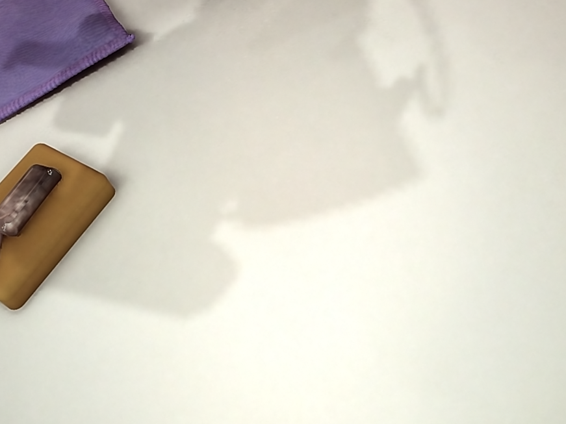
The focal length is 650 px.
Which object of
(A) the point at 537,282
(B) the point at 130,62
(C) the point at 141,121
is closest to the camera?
(A) the point at 537,282

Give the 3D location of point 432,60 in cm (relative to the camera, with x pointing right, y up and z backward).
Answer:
(6.2, 6.3, -26.8)

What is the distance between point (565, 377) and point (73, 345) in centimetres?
16.0

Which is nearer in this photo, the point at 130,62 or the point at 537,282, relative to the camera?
the point at 537,282

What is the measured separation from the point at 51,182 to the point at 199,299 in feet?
0.25

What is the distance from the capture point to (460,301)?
20.9 centimetres

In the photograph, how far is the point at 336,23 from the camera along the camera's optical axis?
0.29 m

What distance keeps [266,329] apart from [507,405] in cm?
7.8

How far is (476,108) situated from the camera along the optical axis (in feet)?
0.82

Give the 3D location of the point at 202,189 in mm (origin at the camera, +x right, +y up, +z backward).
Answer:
(-31, 9, -254)

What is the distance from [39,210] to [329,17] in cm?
15.0

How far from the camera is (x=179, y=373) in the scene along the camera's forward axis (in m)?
0.21

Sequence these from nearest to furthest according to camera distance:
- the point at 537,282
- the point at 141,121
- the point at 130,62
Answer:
the point at 537,282 → the point at 141,121 → the point at 130,62

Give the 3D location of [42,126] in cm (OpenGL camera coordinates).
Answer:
(-10.7, 3.8, -29.0)

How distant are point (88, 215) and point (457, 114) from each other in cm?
14.8

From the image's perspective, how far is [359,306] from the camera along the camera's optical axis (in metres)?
0.21

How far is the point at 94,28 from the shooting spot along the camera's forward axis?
0.997 feet

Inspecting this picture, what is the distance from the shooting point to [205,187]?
25.4 cm

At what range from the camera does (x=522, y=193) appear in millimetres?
227

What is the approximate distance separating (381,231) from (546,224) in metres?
0.06

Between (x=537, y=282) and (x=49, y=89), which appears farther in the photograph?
(x=49, y=89)

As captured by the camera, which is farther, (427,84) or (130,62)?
(130,62)

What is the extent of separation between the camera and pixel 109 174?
0.877ft
